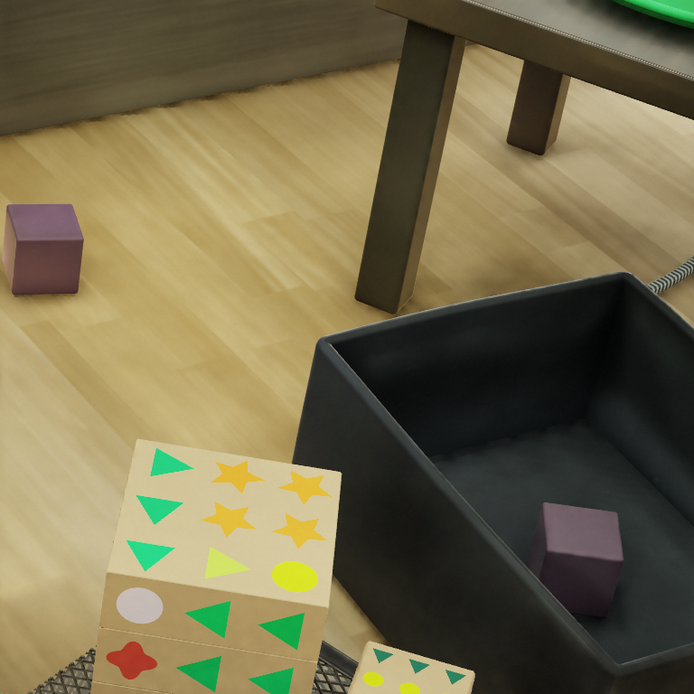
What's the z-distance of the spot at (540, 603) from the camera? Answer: About 64.5 cm
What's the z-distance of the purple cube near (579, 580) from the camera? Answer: About 72.5 cm
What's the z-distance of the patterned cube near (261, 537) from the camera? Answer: About 57.1 cm
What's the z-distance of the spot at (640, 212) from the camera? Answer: About 97.9 cm
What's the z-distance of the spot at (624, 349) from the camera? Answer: About 79.8 cm
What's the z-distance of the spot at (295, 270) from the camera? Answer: About 89.6 cm
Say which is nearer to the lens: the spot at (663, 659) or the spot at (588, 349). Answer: The spot at (663, 659)
